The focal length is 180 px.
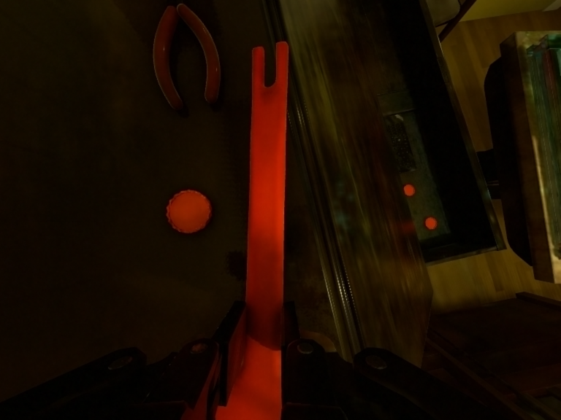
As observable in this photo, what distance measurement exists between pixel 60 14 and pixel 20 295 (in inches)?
9.03

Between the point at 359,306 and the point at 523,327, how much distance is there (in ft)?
4.789

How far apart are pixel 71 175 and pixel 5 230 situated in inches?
2.46

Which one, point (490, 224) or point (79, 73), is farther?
point (490, 224)

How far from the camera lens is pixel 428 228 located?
50.5cm

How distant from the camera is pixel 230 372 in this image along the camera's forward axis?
6.5cm

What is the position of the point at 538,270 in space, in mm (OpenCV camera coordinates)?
(601, 142, 429)

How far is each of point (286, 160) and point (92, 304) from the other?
0.591 ft

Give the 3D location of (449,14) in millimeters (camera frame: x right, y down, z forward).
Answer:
(765, -888, 835)

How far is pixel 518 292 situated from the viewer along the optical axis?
3.787 feet

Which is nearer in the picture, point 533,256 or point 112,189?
point 112,189

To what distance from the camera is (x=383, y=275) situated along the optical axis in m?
0.196

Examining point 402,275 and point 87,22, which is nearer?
point 87,22

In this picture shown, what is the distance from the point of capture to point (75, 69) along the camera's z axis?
0.152 m

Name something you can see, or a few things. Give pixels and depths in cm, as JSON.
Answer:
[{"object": "side cutters", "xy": [167, 19], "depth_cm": 14.5}]

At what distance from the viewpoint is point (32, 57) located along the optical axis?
15.3cm

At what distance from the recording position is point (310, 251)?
0.140 metres

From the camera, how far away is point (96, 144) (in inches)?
5.76
